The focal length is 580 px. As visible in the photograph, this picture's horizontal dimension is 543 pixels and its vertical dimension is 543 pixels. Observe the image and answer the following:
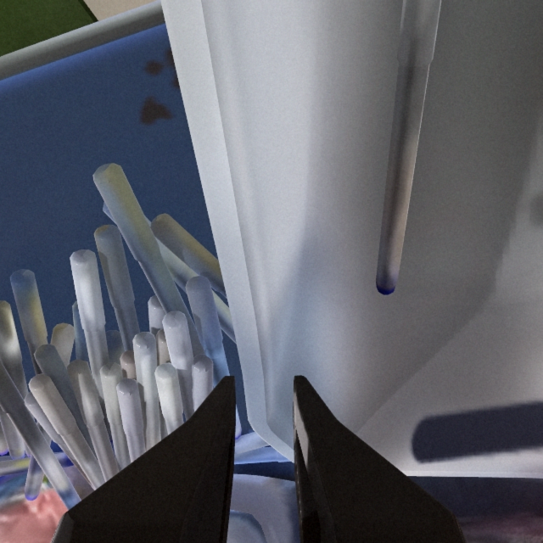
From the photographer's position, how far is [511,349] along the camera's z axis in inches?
9.55

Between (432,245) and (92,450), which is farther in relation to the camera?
(92,450)

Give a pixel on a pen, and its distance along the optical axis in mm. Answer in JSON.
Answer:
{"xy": [131, 389], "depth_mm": 273}

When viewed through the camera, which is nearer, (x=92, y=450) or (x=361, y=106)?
(x=361, y=106)

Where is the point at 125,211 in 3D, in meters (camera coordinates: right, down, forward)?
(-0.050, -0.021, 0.199)

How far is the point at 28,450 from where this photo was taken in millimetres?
351

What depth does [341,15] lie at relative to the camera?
0.17 meters

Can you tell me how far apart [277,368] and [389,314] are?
0.07 metres

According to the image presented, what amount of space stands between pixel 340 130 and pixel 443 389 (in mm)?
114

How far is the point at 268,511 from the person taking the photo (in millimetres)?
352

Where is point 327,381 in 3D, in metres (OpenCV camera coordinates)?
(0.023, 0.044, 0.233)

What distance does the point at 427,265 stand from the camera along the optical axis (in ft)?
0.80

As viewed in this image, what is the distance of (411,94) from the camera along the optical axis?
0.576 ft

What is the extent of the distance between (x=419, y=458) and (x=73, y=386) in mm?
165

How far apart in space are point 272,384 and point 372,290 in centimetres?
7.9

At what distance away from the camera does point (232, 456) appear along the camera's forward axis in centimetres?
14.9

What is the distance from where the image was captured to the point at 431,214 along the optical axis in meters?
0.22

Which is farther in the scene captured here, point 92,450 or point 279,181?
point 92,450
